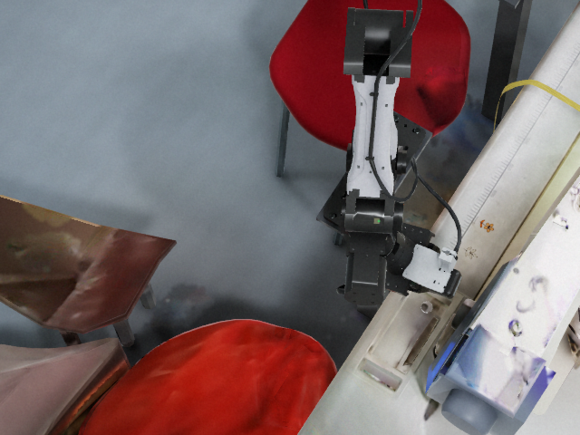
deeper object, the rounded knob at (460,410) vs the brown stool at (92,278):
brown stool
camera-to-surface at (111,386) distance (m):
3.71
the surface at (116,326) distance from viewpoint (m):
3.68
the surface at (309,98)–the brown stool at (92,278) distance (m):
0.49
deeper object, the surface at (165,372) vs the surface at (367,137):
surface at (165,372)
